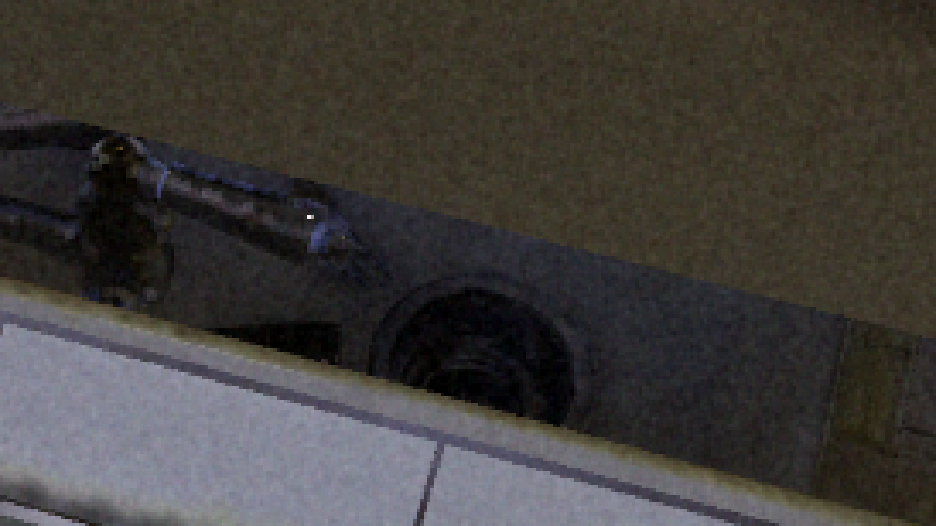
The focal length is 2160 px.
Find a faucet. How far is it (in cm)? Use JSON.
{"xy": [117, 165], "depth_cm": 63.7}
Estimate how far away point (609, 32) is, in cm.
24.8
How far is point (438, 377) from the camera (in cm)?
108.7
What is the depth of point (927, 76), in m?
0.239
